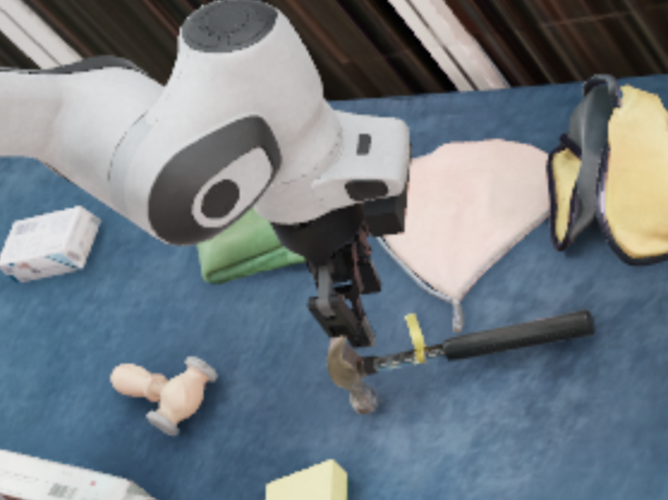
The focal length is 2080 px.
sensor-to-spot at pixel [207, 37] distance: 1.5 meters
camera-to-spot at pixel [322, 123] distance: 1.5 meters
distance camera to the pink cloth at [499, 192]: 1.9 meters
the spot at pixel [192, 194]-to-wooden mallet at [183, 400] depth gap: 0.5 meters
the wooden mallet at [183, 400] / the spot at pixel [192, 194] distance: 0.5 meters
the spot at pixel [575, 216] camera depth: 1.8 meters
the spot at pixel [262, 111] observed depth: 1.5 meters
